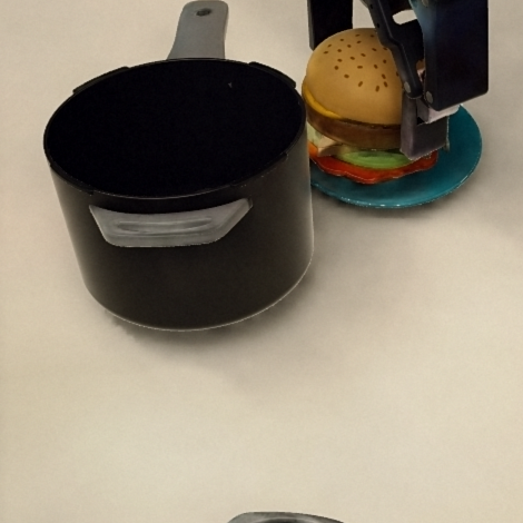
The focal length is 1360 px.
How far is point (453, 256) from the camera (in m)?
0.67
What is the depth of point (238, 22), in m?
0.79
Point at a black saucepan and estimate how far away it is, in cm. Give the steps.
Position in the image: (209, 250)
Edge pixels: (61, 207), (306, 133)
Span in pixels = √((306 - 61)² + (207 - 133)²) = 256 px
Actual span ≈ 10.8 cm
Depth = focal length · actual span / span in pixels = 1360 · 10.8 / 256 = 57.4 cm
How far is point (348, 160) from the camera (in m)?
0.67
